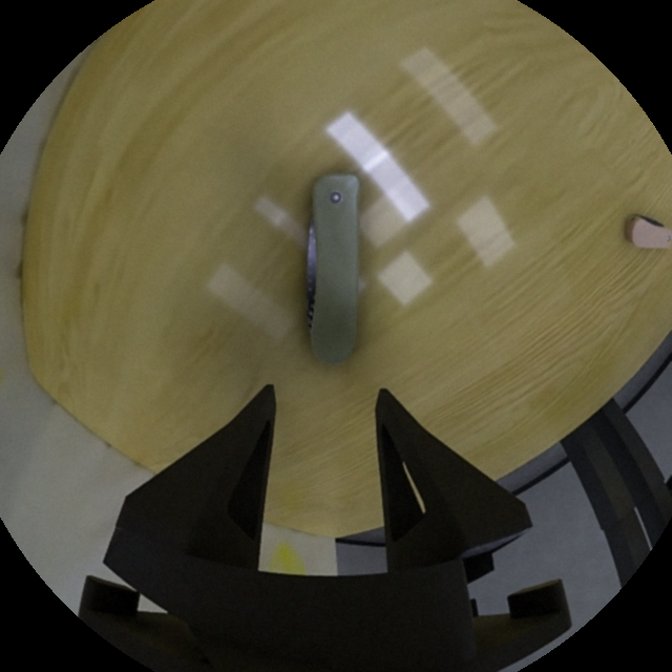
<question>What's the distance between the spot at pixel (415, 311) and the spot at pixel (392, 204)?
A) 6.0cm
B) 0.8cm
C) 1.6cm
D) 3.1cm</question>
<answer>A</answer>
<question>Depth of the spot at pixel (313, 419) minus depth of the spot at pixel (442, 204)?
A) 8.4cm
B) 14.6cm</question>
<answer>A</answer>
<question>Give me the range from the camera to the spot at pixel (302, 87).
A) 4.7cm
B) 7.8cm</question>
<answer>B</answer>
<question>Estimate the distance from the camera to the spot at pixel (415, 311).
A) 14.2cm
B) 5.5cm
C) 8.8cm</question>
<answer>A</answer>
<question>Range to the spot at pixel (38, 332)?
A) 7.0cm
B) 14.5cm
C) 3.4cm</question>
<answer>B</answer>
<question>Give me the depth of the spot at pixel (521, 188).
A) 17.6cm
B) 10.0cm
C) 31.1cm</question>
<answer>B</answer>
<question>What depth would a depth sensor at the camera report for the spot at pixel (392, 204)?
A) 23.7cm
B) 11.0cm
C) 2.4cm
D) 5.1cm</question>
<answer>B</answer>
<question>What's the spatial distance between the spot at pixel (521, 188) and the spot at pixel (313, 419)?
A) 31.3cm
B) 20.6cm
C) 72.2cm
D) 47.5cm</question>
<answer>B</answer>
